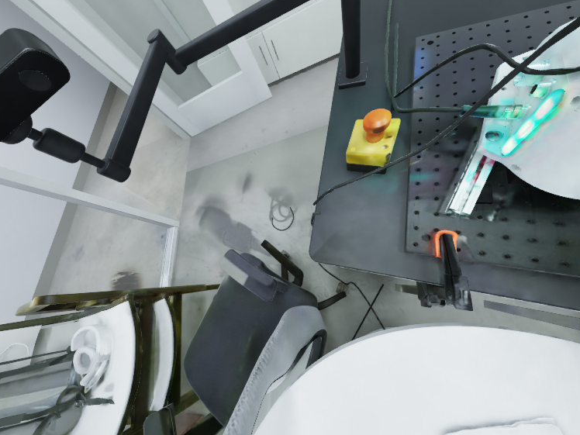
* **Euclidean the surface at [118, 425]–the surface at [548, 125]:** 118.7cm
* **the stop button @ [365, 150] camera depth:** 30.8cm
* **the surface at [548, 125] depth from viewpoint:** 18.4cm
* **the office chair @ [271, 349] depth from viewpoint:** 27.6cm
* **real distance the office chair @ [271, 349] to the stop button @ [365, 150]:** 35.0cm
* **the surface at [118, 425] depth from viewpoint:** 59.1cm
